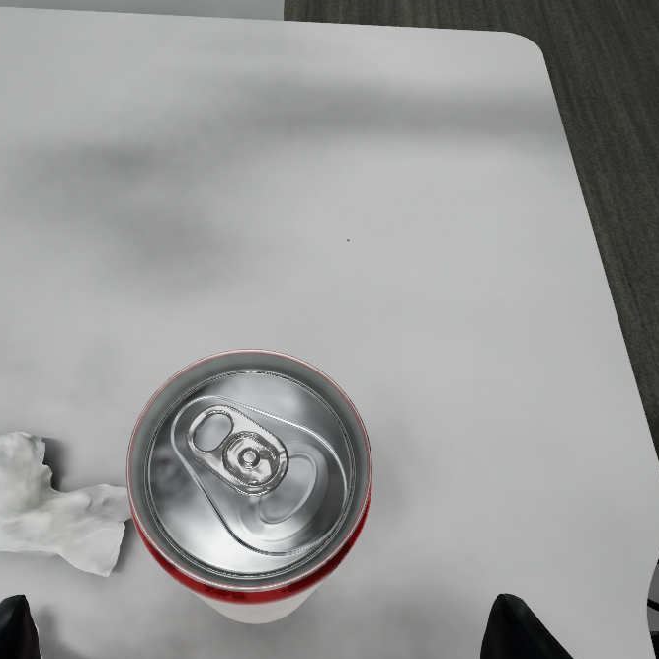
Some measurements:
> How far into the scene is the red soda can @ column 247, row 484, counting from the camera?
About 114 mm.
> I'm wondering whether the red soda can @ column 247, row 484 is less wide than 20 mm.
No.
